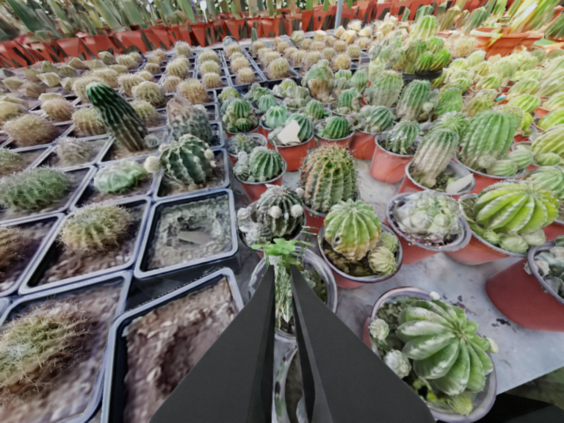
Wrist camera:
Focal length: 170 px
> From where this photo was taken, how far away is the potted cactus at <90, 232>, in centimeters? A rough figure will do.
25
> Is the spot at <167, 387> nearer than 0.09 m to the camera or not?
No
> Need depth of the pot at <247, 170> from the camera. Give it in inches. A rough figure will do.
15
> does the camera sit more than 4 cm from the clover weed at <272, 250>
Yes
